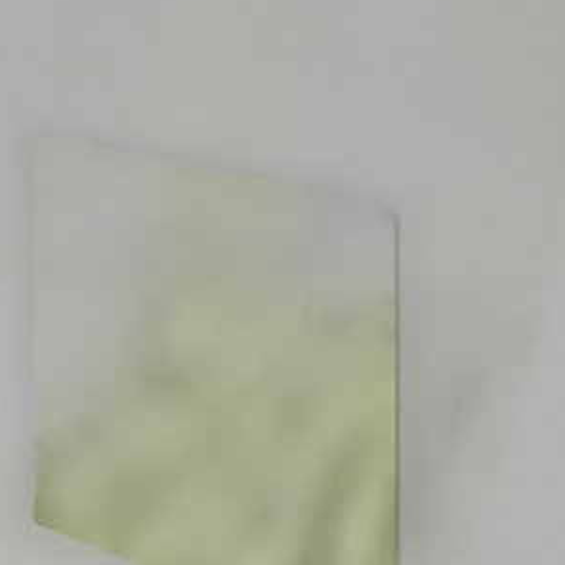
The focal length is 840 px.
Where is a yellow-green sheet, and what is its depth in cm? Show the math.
Pixel: (167, 329)
Edges: (32, 397), (395, 397)
Span in pixels = 395 - 32 = 363 px
Real span ≈ 6.9 cm
Depth = focal length * real span / span in pixels = 840 * 6.9 / 363 = 16.0 cm
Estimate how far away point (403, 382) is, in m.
0.169
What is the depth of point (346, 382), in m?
0.165
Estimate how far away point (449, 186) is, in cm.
18.0
